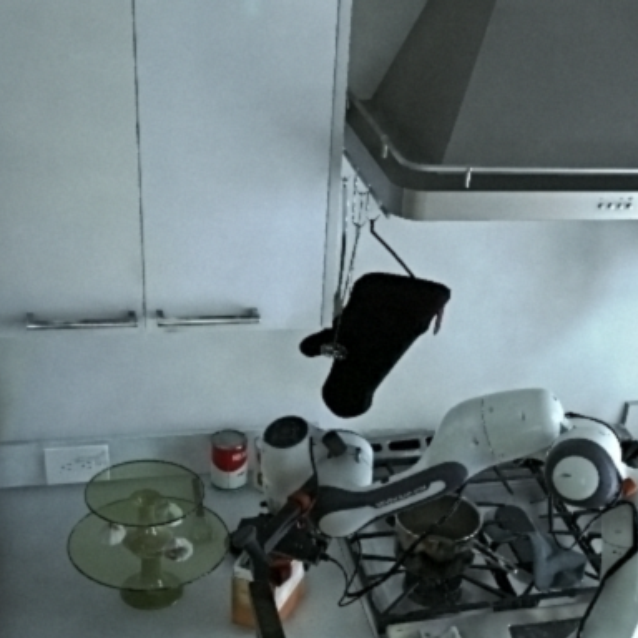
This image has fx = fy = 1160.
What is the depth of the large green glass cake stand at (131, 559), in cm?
199.2
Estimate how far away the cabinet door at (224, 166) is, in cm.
182.3
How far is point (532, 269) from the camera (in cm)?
251.9
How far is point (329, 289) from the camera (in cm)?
202.8
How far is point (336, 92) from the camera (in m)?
1.839
